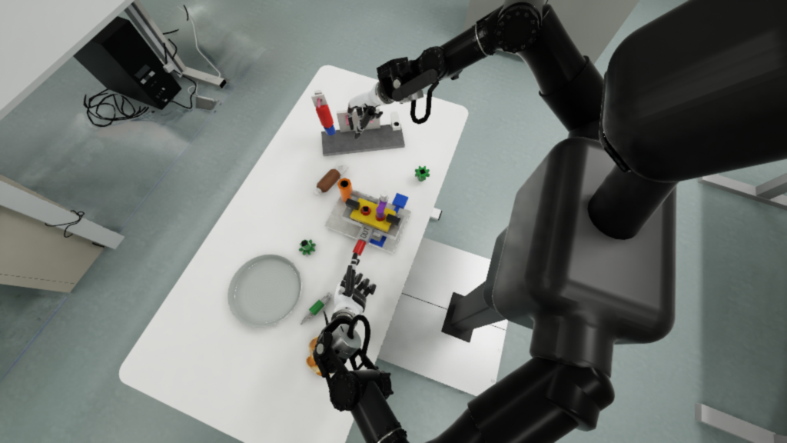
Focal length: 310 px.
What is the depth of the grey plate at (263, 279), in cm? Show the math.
True span ≈ 18.4 cm
Edges: (240, 266), (288, 314)
Apparent span = sqrt((288 - 240)^2 + (314 - 266)^2) = 68 px
Distance = focal length * true span / apparent span = 310 * 18.4 / 68 = 83.9 cm
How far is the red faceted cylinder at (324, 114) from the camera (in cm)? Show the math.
True span ≈ 10.3 cm
Edges: (317, 94), (329, 127)
Apparent span = sqrt((329 - 317)^2 + (127 - 94)^2) = 35 px
Distance = focal length * true span / apparent span = 310 * 10.3 / 35 = 91.2 cm
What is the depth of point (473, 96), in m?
2.096
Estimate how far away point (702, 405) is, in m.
1.374
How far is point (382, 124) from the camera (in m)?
1.057
